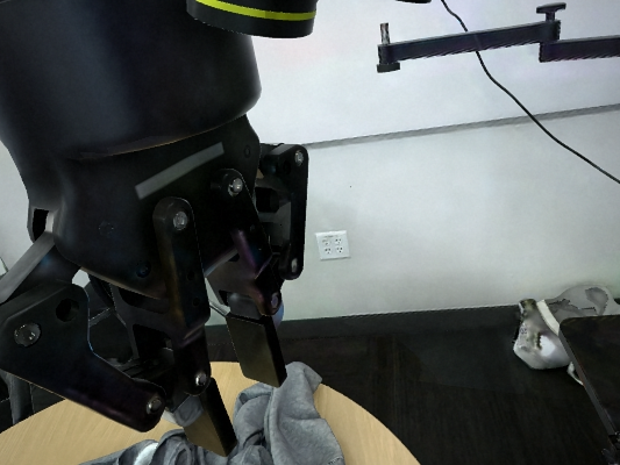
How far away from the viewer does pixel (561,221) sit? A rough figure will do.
The camera is 5 feet from pixel (561,221).
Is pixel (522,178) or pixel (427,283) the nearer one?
Pixel (522,178) is the nearer one.
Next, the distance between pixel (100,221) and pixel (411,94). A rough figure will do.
5 feet
